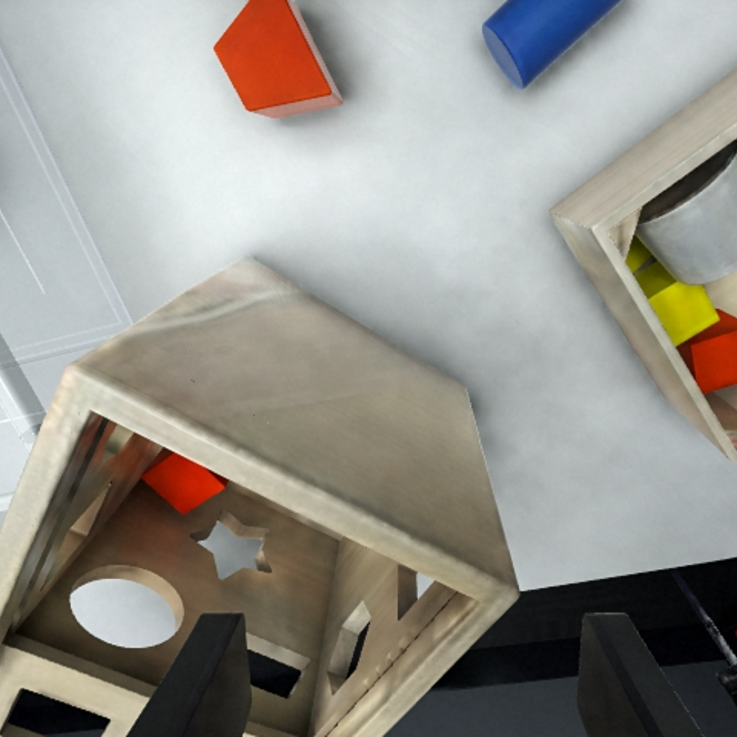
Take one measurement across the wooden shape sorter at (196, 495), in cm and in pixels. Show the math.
Physical span ≈ 14.6 cm
Opposite edges: (14, 495), (494, 495)
Span in the image = 494 − 14 = 480 px
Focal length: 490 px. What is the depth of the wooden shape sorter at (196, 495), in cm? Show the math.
Distance = focal length × physical span ÷ span in the image = 490 × 14.6 ÷ 480 = 14.9 cm
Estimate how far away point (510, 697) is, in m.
1.251
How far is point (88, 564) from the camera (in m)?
0.212
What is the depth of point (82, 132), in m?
0.224
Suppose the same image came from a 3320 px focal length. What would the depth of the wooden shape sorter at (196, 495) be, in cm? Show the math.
Distance = focal length × physical span ÷ span in the image = 3320 × 14.6 ÷ 480 = 101.0 cm
